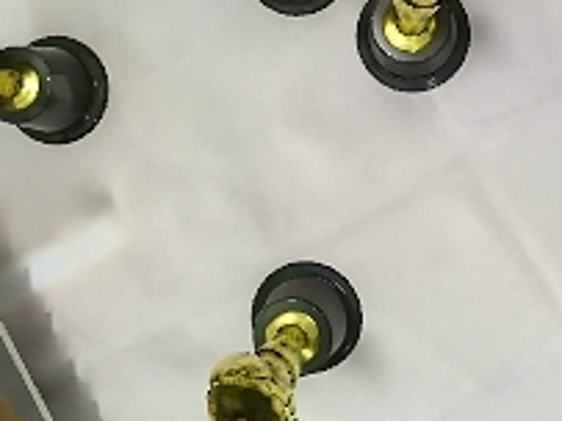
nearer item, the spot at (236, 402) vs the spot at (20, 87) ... the spot at (236, 402)
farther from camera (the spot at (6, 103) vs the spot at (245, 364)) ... the spot at (6, 103)
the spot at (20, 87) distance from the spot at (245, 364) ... 16.1 centimetres
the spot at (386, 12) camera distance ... 25.6 centimetres
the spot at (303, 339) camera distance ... 27.3 centimetres
